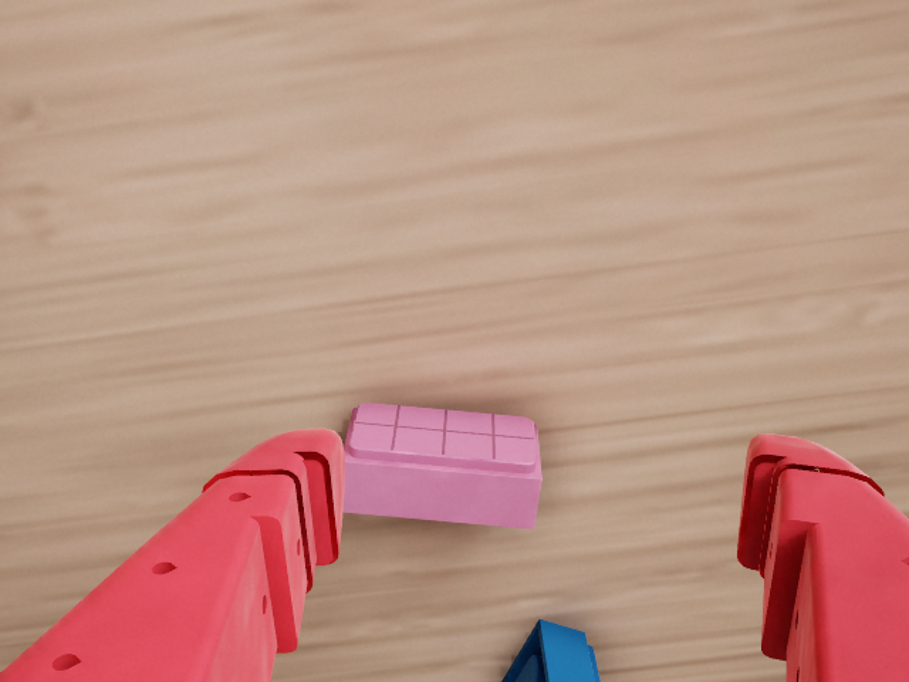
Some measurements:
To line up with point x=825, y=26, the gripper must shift right.
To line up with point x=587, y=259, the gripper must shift right.
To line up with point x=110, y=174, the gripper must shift left.
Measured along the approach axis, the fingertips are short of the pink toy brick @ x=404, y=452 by 43 millimeters.
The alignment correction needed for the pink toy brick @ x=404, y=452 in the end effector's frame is 10 millimeters to the left and 29 millimeters down.
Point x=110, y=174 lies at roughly 140 millimeters from the camera.
